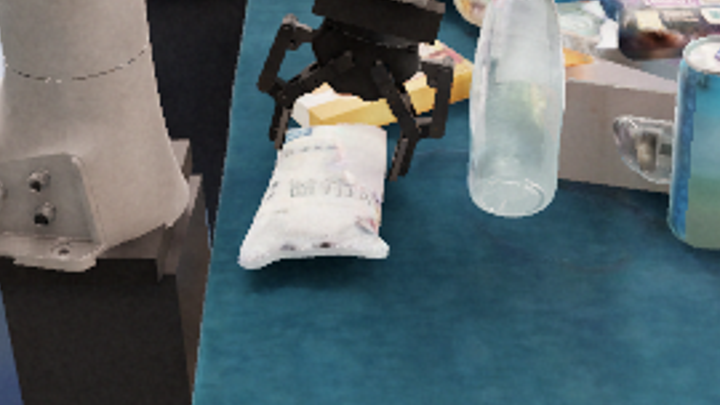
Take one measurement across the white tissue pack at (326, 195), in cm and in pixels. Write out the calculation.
Actual span ~ 8.7 cm
Edges: (264, 195), (381, 195)
Span in pixels = 381 - 264 = 117 px
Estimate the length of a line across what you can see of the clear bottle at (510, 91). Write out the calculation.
Actual span ~ 6.8 cm
Edges: (469, 91), (564, 91)
Span in pixels = 564 - 469 = 95 px
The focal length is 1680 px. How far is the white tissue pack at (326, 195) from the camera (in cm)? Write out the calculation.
Depth = focal length * actual span / span in pixels = 1680 * 8.7 / 117 = 124.9 cm
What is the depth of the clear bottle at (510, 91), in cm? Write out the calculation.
Depth = focal length * actual span / span in pixels = 1680 * 6.8 / 95 = 120.3 cm
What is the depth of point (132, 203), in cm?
126.1
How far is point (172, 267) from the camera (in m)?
1.273
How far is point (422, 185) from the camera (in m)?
1.325
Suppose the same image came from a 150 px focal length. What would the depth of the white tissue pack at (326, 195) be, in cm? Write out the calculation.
Depth = focal length * actual span / span in pixels = 150 * 8.7 / 117 = 11.2 cm
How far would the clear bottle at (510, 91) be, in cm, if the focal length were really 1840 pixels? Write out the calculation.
Depth = focal length * actual span / span in pixels = 1840 * 6.8 / 95 = 131.7 cm
